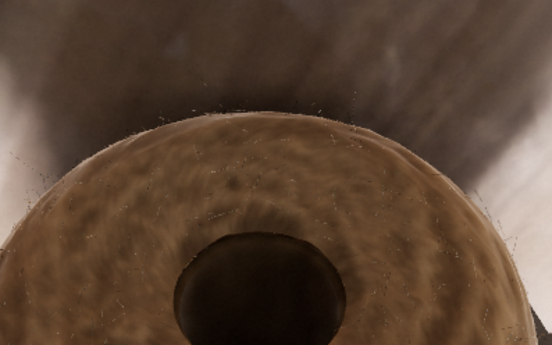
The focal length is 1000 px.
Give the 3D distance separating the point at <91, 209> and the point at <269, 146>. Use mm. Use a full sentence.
A straight line from the point at <91, 209> to the point at <269, 146> would be 25 mm long.
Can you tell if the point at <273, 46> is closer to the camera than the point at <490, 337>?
no
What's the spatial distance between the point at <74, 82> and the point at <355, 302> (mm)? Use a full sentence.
A straight line from the point at <74, 82> to the point at <355, 302> would be 57 mm long.
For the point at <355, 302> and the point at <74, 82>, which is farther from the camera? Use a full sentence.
Comparing the point at <355, 302> with the point at <74, 82>, the object at greater depth is the point at <74, 82>.
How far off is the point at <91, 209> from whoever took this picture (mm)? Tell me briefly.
The depth at the point at <91, 209> is 126 mm.
